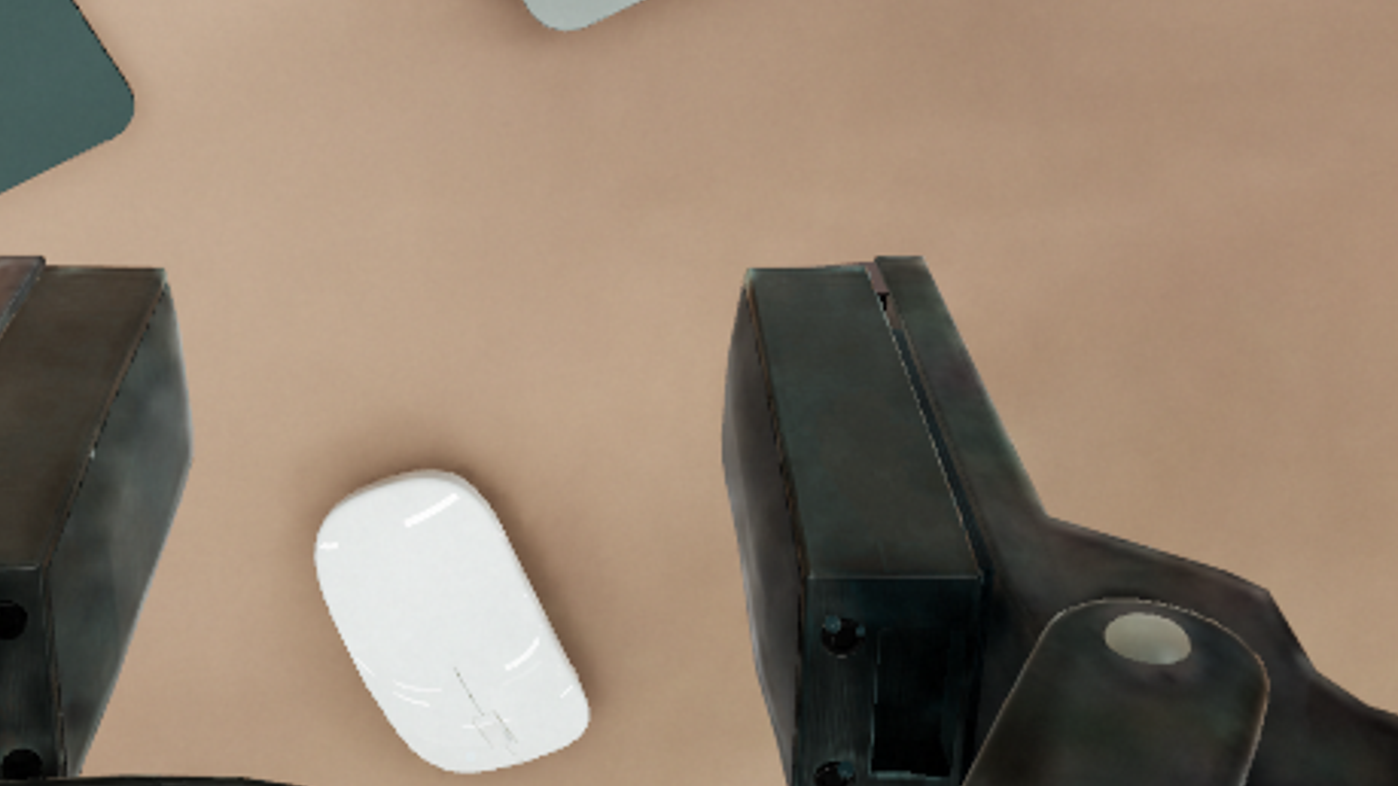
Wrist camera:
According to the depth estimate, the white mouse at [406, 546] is 20 in from the camera.
